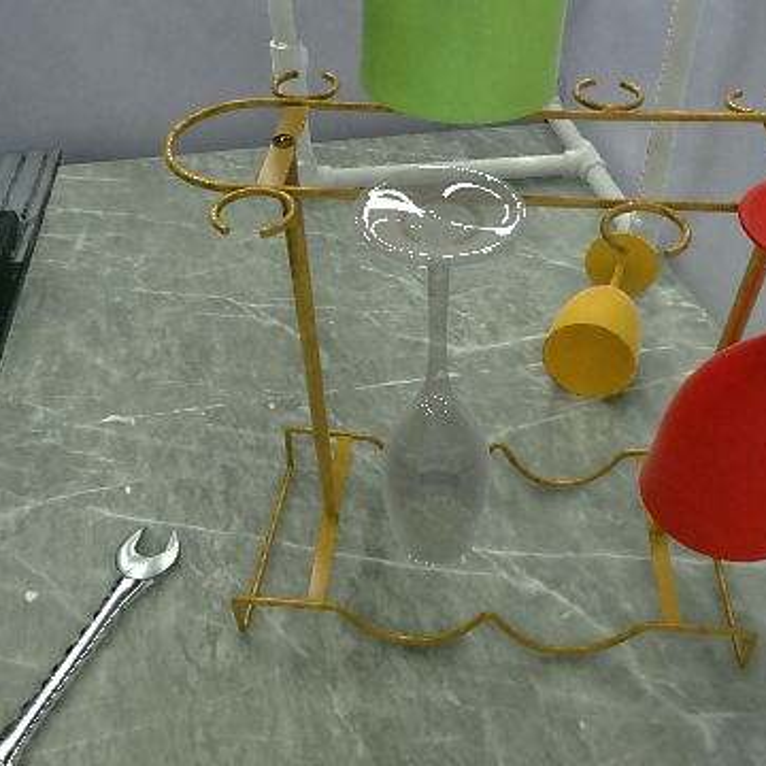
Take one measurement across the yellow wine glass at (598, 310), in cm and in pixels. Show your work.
True span: about 6.8 cm
Endpoints: (572, 298), (642, 331)
Span in pixels = sqrt((642 - 572)^2 + (331 - 298)^2) = 77 px
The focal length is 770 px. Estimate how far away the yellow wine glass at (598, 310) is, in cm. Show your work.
Depth = focal length * true span / span in pixels = 770 * 6.8 / 77 = 68.0 cm
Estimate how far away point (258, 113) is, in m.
1.08
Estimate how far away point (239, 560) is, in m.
0.58
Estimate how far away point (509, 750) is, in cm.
47.8
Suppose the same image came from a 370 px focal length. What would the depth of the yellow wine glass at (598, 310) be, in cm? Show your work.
Depth = focal length * true span / span in pixels = 370 * 6.8 / 77 = 32.7 cm
